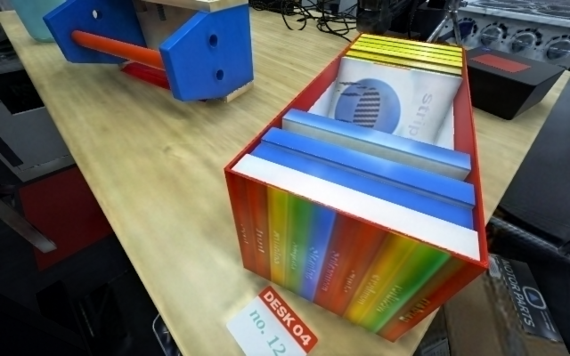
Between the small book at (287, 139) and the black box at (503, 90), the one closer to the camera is the small book.
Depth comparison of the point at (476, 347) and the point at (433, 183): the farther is the point at (476, 347).
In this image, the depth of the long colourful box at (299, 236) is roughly 0.120 meters.
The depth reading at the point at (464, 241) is 0.090 meters.
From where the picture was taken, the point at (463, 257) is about 0.084 meters away.
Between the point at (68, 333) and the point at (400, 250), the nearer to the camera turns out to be the point at (400, 250).
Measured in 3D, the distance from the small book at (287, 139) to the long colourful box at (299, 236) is 0.050 meters.
